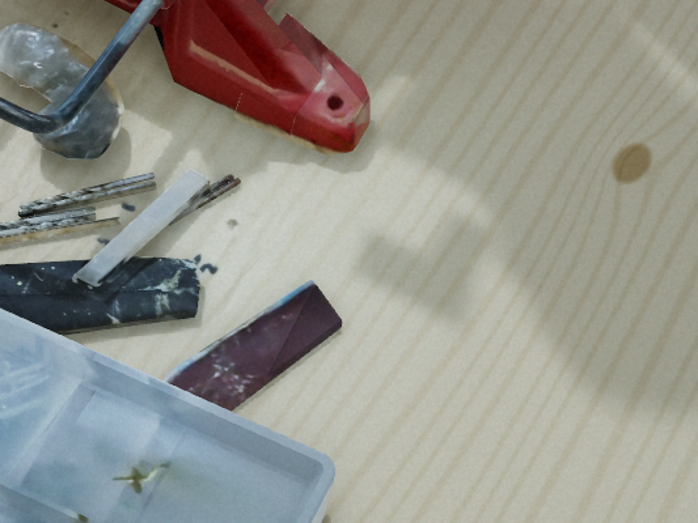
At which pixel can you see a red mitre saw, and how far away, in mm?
(245, 52), 1517 mm

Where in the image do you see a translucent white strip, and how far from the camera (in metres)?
[110, 263], 1.481 metres

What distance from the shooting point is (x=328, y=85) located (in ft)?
5.072

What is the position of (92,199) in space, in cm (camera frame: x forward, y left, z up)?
(151.5, 13.4, 3.3)

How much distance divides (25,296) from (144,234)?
0.071 metres

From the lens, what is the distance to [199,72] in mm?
1546

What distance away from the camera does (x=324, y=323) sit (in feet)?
4.883

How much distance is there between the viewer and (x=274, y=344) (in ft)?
4.852

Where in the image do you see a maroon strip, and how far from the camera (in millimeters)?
[279, 327], 1484 millimeters

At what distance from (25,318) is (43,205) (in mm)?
72

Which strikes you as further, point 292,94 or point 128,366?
point 292,94

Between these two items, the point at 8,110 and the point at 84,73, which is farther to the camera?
the point at 84,73

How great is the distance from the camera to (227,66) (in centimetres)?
153.0

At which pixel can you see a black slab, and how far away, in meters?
(28,293), 1.472 meters

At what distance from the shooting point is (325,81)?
1.547 meters

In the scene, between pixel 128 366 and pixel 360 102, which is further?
pixel 360 102

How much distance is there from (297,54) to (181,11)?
6.8 cm

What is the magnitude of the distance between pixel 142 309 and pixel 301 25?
194 millimetres

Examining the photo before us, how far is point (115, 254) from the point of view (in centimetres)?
148.5

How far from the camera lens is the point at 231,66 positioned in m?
1.529

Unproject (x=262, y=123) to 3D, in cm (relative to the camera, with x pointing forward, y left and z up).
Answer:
(155.0, 4.6, 7.4)
